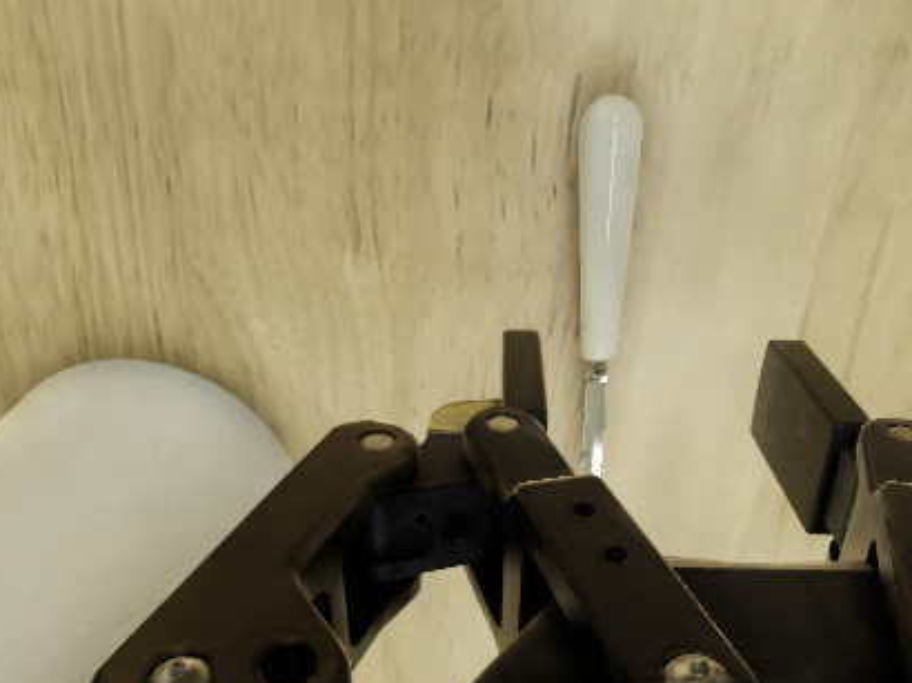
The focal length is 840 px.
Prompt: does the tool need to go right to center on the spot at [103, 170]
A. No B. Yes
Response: A. No

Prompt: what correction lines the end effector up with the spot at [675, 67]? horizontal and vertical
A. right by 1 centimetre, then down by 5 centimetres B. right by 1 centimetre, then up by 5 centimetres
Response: B. right by 1 centimetre, then up by 5 centimetres

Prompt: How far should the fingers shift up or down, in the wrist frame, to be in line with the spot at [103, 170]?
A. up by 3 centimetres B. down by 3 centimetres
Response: A. up by 3 centimetres

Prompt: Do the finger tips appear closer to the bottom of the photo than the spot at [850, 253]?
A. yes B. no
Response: A. yes

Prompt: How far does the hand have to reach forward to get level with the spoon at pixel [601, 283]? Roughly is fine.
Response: 3 centimetres

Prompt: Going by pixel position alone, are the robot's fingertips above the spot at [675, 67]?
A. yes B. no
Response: B. no

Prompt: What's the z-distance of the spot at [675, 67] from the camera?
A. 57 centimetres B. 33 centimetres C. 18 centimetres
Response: C. 18 centimetres

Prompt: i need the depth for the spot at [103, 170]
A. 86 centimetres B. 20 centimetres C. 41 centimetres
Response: B. 20 centimetres

